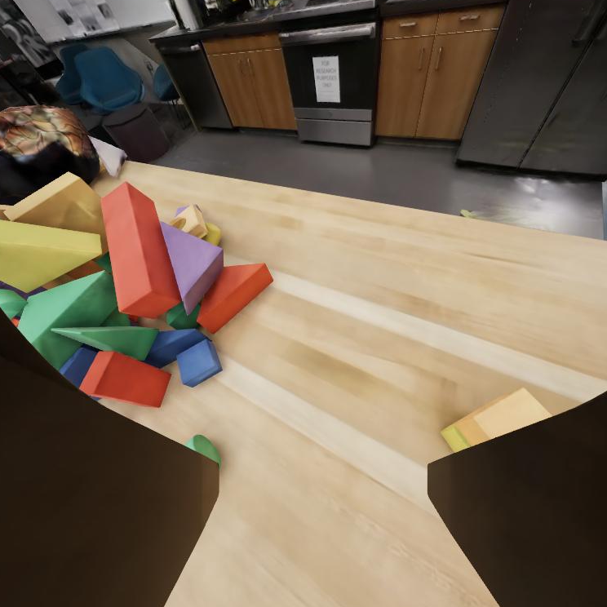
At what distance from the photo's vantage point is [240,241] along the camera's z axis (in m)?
0.385

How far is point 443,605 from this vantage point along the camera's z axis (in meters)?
0.158

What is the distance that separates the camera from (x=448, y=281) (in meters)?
0.276

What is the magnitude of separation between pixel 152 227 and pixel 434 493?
31.6cm

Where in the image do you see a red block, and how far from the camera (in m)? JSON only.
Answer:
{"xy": [138, 379], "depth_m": 0.242}

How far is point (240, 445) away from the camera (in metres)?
0.231

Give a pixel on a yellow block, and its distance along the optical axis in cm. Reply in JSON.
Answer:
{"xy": [28, 269], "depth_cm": 22.0}

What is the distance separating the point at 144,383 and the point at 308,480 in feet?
0.612

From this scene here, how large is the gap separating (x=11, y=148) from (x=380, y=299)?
0.754m

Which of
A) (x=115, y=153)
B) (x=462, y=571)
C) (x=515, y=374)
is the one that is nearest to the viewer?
(x=462, y=571)

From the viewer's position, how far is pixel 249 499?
20.8 cm

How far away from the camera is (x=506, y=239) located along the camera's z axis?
29.0 centimetres

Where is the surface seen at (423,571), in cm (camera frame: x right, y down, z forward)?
(8.4, 18.7, 16.7)

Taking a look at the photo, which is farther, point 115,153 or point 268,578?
point 115,153

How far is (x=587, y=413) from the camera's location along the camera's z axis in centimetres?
3.8

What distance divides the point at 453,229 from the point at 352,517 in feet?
1.104

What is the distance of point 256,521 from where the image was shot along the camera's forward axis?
0.200 m

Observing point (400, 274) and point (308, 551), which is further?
point (400, 274)

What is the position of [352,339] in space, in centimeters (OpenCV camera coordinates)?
(5.4, 3.9, 26.3)

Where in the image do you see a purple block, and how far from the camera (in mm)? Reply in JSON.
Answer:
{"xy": [188, 268], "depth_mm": 251}
